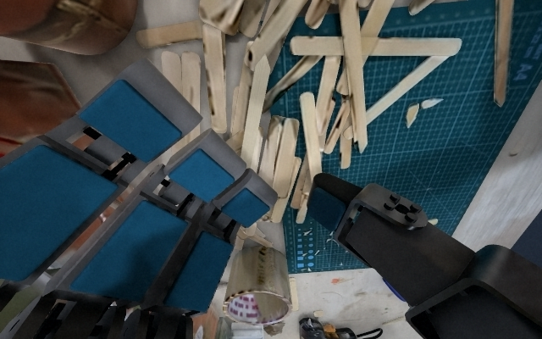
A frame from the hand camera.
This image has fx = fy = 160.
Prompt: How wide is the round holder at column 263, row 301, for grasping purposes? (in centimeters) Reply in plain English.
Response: From the image, the width of the round holder at column 263, row 301 is estimated at 7.5 centimetres.

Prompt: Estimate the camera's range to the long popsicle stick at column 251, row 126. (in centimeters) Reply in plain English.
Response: The long popsicle stick at column 251, row 126 sits 14.2 centimetres from the camera.

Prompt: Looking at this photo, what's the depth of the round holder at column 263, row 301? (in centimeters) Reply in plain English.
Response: The range from the camera to the round holder at column 263, row 301 is 23.7 centimetres.

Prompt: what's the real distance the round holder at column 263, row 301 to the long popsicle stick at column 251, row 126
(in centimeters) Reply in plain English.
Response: The vector from the round holder at column 263, row 301 to the long popsicle stick at column 251, row 126 has a length of 24.5 centimetres.

